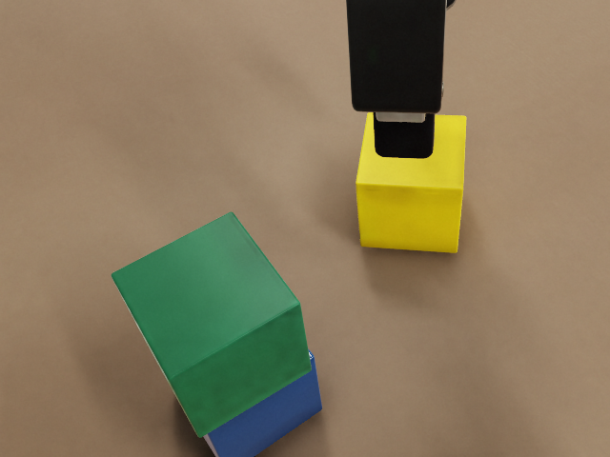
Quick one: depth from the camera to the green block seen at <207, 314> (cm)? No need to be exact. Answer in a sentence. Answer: The camera is 23 cm from the green block seen at <207, 314>.
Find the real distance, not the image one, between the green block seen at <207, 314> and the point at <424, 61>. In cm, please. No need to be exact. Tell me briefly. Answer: It's about 10 cm.
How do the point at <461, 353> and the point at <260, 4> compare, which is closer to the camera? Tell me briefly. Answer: I'd say the point at <461, 353>.
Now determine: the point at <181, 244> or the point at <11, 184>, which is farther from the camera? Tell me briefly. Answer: The point at <11, 184> is farther.
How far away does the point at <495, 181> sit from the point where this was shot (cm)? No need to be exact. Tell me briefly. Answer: The depth is 39 cm.
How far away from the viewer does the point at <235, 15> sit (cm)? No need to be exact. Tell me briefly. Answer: Looks like 51 cm.
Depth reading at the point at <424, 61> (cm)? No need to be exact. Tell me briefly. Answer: It's about 20 cm away.
